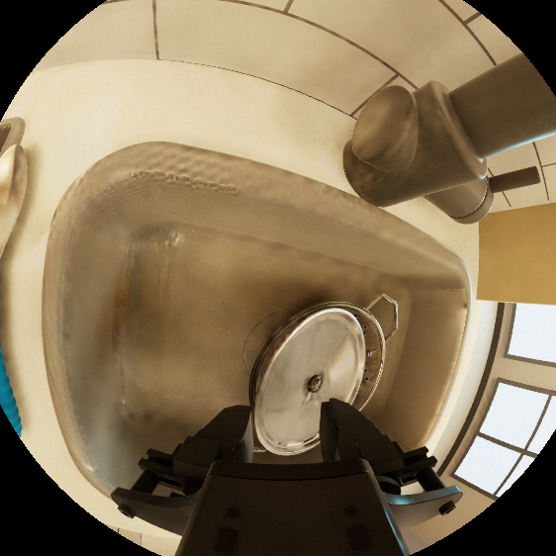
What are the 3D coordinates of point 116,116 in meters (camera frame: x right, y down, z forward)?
(-0.064, -0.061, 0.051)

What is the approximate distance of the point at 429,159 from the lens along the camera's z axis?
4.6 centimetres

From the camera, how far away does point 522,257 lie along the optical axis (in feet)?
0.294

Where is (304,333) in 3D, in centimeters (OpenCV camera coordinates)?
(1.3, 2.8, 10.8)

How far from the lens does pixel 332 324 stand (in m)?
0.123

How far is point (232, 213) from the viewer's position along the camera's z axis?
88 millimetres

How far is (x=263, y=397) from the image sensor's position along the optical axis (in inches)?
3.62

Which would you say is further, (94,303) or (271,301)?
(271,301)

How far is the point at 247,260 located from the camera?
0.138 m

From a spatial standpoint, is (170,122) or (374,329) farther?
(374,329)

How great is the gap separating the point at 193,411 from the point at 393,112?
0.192 m

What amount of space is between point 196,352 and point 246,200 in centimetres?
10.4

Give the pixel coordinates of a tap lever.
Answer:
(518, 181)

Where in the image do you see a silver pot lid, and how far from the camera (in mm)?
(327,368), 128 mm

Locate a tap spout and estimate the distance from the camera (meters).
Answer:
(476,105), 0.026 meters

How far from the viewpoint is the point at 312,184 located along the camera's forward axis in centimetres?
7.3

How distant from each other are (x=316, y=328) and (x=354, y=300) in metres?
0.066

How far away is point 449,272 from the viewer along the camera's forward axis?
0.114 metres

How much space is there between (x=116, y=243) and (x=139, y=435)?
5.05 inches

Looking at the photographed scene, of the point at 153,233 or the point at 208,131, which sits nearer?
the point at 208,131
